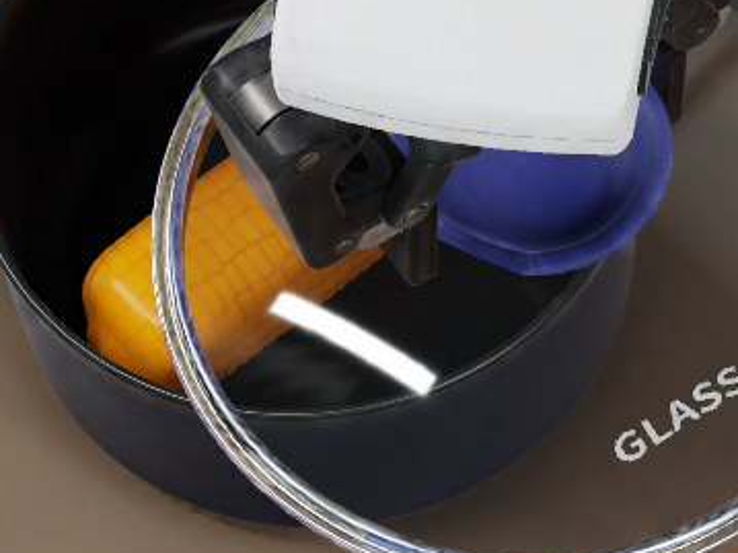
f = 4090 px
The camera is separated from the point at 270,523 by 41.5 in.
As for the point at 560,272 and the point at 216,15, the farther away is the point at 216,15.
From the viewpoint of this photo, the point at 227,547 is 41.7 in away.
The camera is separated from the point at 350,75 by 27.4 in.
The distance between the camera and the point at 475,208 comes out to 35.4 in.
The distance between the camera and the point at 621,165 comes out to 35.4 in.
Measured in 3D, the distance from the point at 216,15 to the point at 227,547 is 6.1 in.
